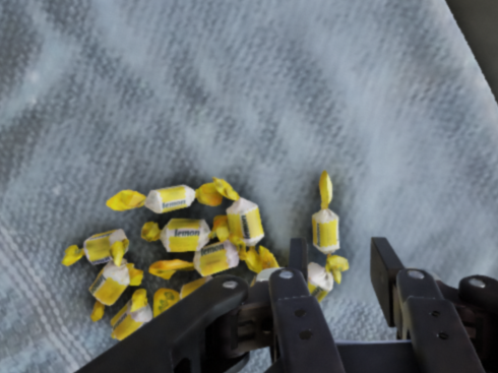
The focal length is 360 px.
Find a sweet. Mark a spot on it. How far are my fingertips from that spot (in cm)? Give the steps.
Where the fingertips would meet: at (337, 256), depth ~ 16.7 cm
Sweet: at (322, 235), depth ~ 18.7 cm
Ahead = object depth - fingertip depth = 18.7 - 16.7 = 2.0 cm
Right of the fingertips ~ -0.6 cm
Down from the fingertips ~ -0.5 cm
Distance = sqrt(ahead**2 + right**2 + down**2) = sqrt(2.0**2 + (-0.6)**2 + (-0.5)**2) = 2.1 cm
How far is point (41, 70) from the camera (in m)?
0.189
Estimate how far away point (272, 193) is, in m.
0.199
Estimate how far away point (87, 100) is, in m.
0.193
